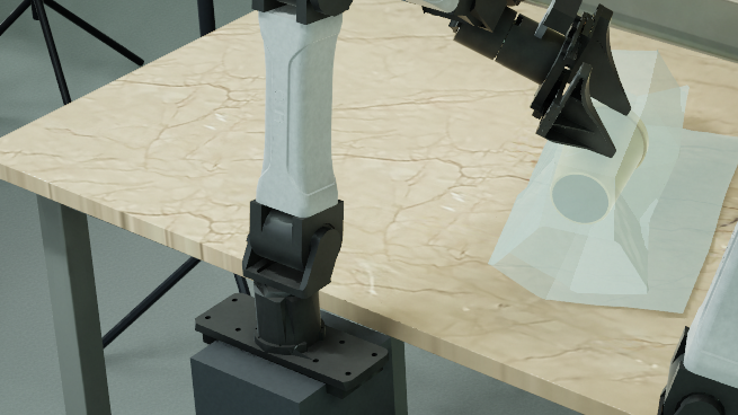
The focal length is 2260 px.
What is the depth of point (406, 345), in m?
3.57
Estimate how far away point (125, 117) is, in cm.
267.0
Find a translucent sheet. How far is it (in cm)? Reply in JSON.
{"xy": [654, 191], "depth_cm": 239.6}
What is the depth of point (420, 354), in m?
3.55
